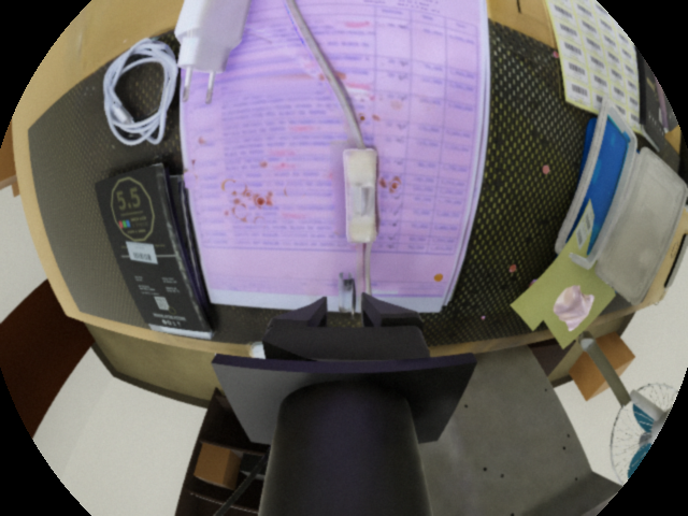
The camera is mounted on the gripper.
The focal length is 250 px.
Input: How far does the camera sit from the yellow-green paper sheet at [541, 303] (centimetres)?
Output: 19.5 cm
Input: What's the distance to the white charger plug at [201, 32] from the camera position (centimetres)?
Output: 8.0 cm
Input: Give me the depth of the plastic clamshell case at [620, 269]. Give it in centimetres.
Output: 15.7 cm
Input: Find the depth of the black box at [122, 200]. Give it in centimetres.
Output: 14.3 cm
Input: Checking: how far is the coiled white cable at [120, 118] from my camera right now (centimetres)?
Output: 11.4 cm
